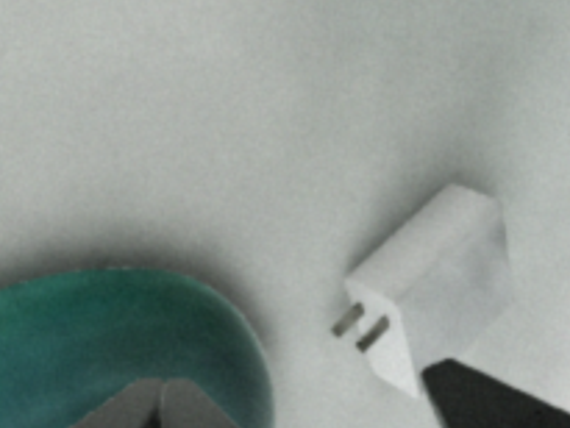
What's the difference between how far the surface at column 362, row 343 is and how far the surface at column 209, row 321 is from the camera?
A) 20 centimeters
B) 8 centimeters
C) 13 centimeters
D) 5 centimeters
D

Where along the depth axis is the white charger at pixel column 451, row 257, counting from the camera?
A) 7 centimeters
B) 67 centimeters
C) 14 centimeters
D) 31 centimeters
D

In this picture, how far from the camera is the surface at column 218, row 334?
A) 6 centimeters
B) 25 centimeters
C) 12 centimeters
B

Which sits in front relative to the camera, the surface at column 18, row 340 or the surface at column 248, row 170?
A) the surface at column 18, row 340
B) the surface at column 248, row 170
A

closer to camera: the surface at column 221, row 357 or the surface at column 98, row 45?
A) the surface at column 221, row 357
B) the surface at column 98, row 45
B

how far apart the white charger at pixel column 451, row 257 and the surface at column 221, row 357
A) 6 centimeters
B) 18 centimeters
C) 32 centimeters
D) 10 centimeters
D

